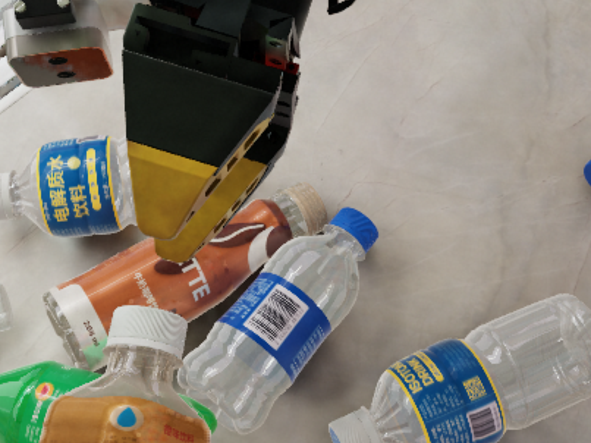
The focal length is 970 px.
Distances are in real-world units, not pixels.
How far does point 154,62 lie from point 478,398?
273 millimetres

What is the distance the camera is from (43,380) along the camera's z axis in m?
0.544

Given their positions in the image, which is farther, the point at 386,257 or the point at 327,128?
the point at 327,128

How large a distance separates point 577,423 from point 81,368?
0.973 ft

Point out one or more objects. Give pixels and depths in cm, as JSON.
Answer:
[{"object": "clear plastic bottle", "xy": [219, 376], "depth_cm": 54.2}]

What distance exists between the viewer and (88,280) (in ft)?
1.872

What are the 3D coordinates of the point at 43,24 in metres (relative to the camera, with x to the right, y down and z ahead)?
(-0.107, -0.084, 0.409)

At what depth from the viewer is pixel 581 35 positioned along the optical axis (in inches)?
28.37

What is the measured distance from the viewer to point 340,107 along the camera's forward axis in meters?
0.697

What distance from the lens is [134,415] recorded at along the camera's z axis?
0.347m

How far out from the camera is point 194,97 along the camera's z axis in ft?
1.185

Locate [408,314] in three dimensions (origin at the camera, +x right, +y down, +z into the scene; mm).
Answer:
(72, 59, 620)

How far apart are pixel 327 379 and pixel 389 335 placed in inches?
1.92

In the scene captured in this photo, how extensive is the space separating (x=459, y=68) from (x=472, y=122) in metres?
0.048

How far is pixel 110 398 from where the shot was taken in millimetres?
353

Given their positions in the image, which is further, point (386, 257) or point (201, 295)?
point (386, 257)

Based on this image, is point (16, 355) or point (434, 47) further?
point (434, 47)

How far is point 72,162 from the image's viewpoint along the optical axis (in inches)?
23.81
